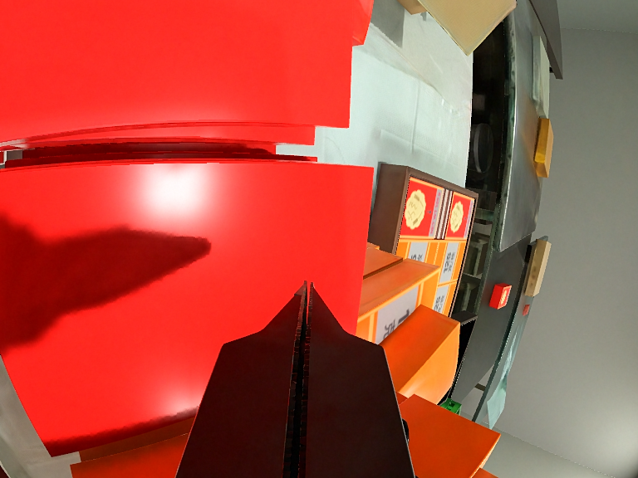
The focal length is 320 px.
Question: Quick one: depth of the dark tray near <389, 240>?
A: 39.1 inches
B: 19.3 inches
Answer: B

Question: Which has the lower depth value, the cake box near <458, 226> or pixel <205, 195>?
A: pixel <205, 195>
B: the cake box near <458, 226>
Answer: A

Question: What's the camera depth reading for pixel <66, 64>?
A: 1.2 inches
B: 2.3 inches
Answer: B

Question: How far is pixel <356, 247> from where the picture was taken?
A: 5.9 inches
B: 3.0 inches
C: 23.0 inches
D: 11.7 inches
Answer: A

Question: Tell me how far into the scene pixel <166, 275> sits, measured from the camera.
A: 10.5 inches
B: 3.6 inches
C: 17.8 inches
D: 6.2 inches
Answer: B

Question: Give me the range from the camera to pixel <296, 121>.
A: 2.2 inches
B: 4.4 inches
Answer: B

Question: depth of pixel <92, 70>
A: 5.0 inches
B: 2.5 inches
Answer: B

